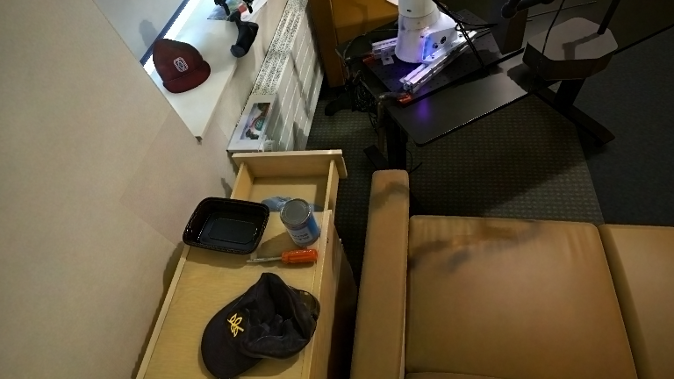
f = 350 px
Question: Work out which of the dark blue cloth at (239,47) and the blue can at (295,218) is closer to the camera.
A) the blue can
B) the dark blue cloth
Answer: A) the blue can

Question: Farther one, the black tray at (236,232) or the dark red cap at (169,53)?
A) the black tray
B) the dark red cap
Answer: B) the dark red cap

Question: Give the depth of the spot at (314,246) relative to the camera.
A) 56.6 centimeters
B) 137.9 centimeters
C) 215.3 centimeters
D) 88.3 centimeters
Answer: D) 88.3 centimeters

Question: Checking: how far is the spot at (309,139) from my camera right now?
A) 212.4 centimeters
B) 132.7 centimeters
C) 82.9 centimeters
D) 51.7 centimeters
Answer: A) 212.4 centimeters

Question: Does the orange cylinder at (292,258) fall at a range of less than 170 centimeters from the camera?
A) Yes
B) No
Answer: A) Yes

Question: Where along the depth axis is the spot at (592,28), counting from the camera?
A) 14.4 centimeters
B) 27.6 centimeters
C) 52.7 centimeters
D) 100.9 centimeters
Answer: D) 100.9 centimeters

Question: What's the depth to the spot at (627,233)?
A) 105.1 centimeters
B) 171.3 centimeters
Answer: A) 105.1 centimeters

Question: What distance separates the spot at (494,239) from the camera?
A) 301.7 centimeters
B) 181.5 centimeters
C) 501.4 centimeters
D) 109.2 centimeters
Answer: D) 109.2 centimeters

